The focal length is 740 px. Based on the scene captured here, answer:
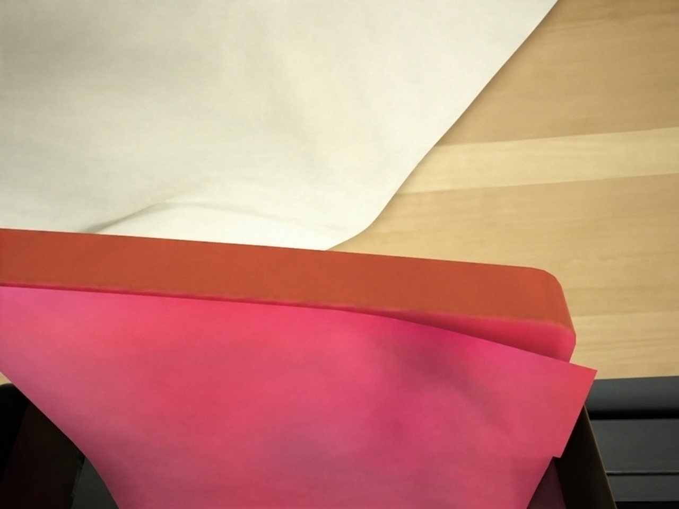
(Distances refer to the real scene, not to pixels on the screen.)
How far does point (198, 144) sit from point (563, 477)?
16.7cm

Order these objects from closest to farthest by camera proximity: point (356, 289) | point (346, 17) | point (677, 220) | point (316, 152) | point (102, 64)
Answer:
1. point (356, 289)
2. point (102, 64)
3. point (346, 17)
4. point (316, 152)
5. point (677, 220)

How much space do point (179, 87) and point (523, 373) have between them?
161 mm

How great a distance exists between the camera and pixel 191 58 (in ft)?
0.691

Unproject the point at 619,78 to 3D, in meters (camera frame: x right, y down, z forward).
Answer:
(0.106, -0.067, 0.280)

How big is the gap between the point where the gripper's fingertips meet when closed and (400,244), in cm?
25.1

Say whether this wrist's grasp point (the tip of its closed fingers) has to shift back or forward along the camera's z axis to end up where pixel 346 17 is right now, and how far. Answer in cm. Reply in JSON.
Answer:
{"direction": "forward", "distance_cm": 12.9}

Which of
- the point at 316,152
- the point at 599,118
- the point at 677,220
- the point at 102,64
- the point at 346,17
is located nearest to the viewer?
the point at 102,64

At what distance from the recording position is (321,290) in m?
0.077

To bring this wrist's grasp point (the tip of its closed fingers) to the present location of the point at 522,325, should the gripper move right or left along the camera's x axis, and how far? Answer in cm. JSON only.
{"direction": "right", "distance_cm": 2.6}

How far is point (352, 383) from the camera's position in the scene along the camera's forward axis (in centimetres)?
8.6

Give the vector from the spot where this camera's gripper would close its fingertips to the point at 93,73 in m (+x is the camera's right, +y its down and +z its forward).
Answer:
(-0.058, -0.067, 0.086)

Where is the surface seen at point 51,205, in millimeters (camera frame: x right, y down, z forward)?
(-84, -14, 214)

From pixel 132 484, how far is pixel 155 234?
0.245 metres

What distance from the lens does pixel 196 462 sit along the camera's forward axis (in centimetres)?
10.0

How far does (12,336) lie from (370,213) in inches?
9.71

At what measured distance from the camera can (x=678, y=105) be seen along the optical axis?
0.948ft

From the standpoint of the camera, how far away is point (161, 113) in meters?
0.213

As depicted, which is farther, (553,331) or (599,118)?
(599,118)

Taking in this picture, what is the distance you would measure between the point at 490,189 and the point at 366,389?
252mm

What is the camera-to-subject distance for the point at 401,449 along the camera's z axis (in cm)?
9.7

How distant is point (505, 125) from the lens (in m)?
0.298

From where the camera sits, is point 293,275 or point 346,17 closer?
point 293,275

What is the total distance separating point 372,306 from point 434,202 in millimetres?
262

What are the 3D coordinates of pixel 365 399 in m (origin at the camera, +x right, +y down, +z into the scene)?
(0.003, 0.017, 0.088)

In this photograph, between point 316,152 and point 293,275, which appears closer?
point 293,275

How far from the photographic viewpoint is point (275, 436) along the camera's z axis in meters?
0.095
